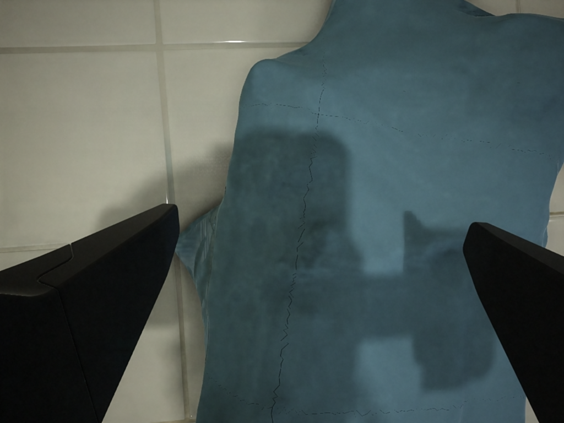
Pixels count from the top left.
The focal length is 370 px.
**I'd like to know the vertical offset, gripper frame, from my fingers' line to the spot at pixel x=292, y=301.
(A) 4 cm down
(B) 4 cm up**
(A)

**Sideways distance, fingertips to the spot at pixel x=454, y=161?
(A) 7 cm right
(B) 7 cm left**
(A)

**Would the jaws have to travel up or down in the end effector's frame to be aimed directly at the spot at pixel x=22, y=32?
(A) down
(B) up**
(B)

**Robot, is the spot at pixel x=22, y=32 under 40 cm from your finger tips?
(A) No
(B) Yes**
(B)

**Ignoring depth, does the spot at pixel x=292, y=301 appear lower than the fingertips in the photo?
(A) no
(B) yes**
(B)

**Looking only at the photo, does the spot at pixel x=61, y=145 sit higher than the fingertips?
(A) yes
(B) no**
(A)

